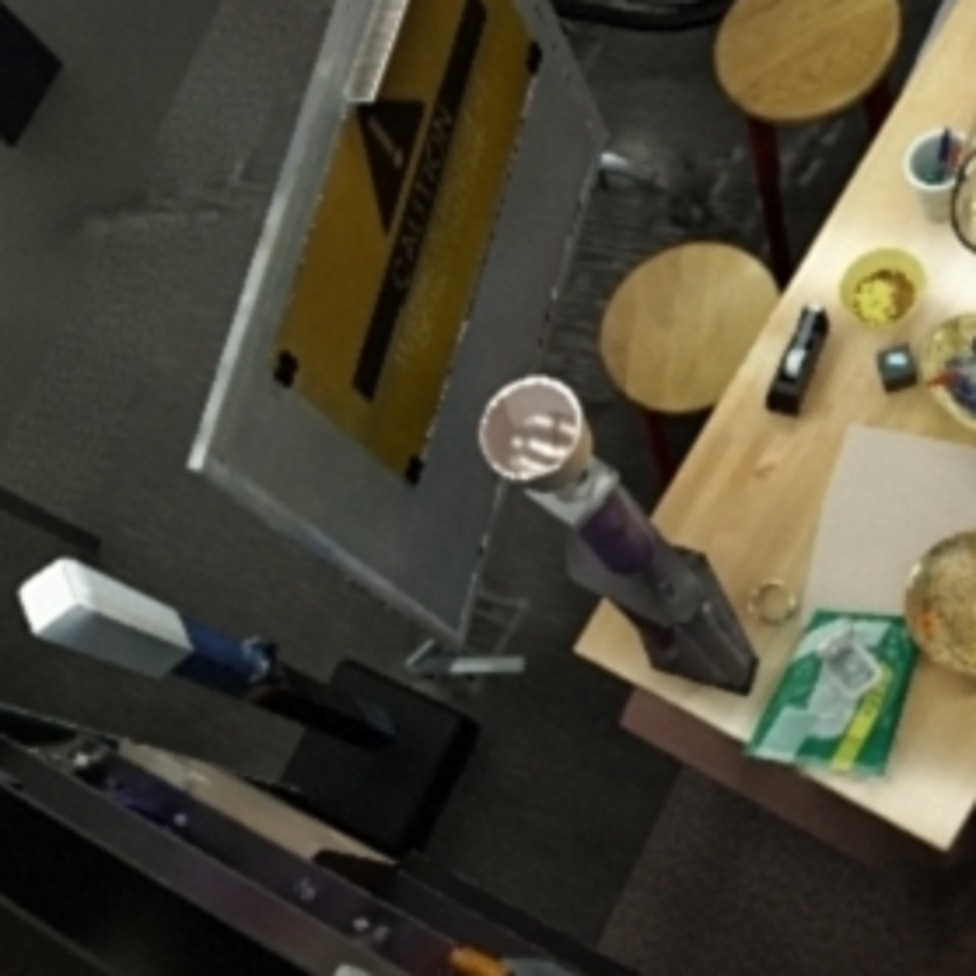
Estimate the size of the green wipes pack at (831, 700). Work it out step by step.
Physical span ≈ 22.6 cm
Opposite edges: (812, 766), (857, 612)
Span in pixels = √((857 - 812)² + (766 - 612)²) = 160 px
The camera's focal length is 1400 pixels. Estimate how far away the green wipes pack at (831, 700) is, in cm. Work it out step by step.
Depth = focal length · physical span / span in pixels = 1400 · 22.6 / 160 = 197.8 cm
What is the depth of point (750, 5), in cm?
261.8
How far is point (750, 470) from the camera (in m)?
2.115
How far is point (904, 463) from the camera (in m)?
2.025
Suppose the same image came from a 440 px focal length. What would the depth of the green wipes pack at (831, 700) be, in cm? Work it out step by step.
Depth = focal length · physical span / span in pixels = 440 · 22.6 / 160 = 62.1 cm
